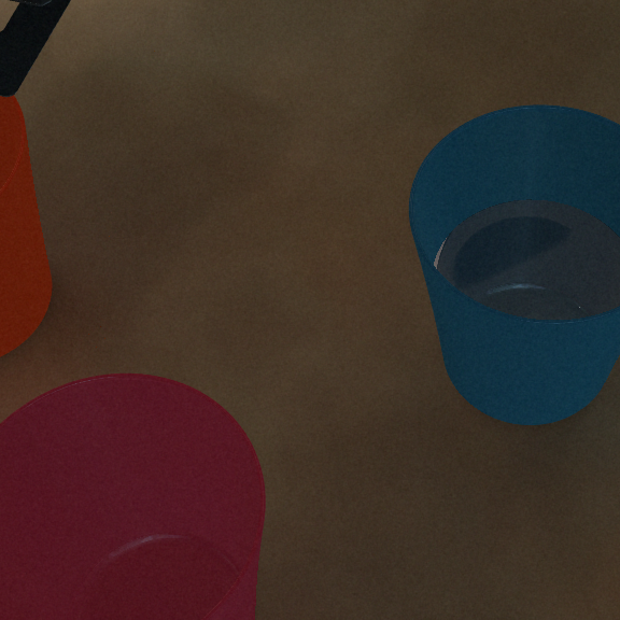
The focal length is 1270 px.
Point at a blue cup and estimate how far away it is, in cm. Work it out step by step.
Position in the image: (523, 185)
Edges: (451, 380), (603, 117)
Apparent span = √((603 - 451)² + (380 - 117)²) = 304 px
Physical span ≈ 9.6 cm
Distance from the camera = focal length × physical span / apparent span = 1270 × 9.6 / 304 = 40.1 cm
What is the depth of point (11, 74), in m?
0.31
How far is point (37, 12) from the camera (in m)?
0.32
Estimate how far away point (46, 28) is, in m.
0.32
